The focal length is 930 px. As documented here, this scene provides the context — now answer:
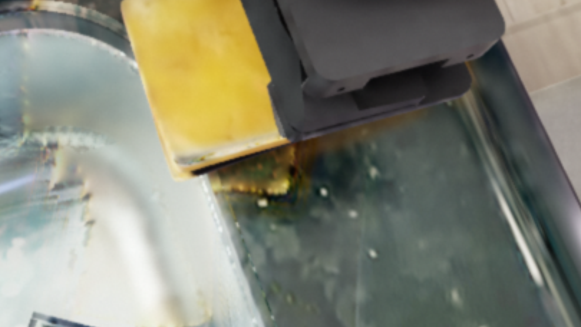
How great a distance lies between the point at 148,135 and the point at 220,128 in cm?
11.1

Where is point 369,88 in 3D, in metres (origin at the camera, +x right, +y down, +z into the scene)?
(0.024, -0.023, 0.290)

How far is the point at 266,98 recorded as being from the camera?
1.150 ft

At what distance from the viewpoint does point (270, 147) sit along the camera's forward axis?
35.6 centimetres

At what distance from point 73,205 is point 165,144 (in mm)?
173

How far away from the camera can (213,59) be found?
1.156 feet

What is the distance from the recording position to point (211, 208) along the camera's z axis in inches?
14.91

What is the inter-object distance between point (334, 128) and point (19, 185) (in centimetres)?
26.7

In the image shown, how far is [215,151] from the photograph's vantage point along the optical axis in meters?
0.343

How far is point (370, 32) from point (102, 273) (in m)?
0.277

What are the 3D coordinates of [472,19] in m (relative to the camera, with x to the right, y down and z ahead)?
(0.054, -0.043, 0.283)

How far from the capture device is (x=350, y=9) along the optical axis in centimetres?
27.1

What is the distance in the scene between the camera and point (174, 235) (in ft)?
1.595

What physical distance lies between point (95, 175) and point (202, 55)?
175mm

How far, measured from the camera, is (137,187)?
0.500 m

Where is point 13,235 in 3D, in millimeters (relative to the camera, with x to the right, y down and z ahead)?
(-150, 39, 498)

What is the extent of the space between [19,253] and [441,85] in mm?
282

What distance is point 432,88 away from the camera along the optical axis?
30.5cm
